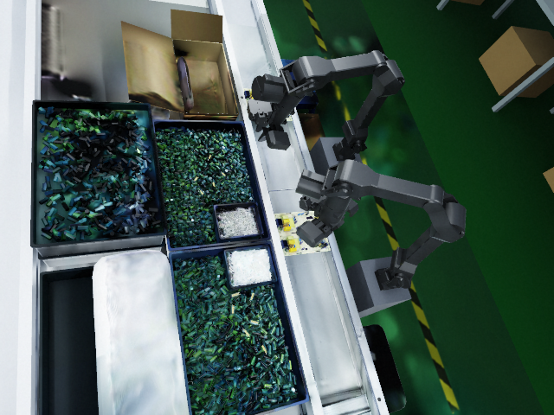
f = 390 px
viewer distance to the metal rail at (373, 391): 96.0 cm.
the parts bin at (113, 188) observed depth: 89.5 cm.
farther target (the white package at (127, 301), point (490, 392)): Point (490, 392).
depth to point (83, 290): 91.9 cm.
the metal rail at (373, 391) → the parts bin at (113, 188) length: 79.8 cm.
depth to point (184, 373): 84.3 cm.
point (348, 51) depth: 275.8 cm.
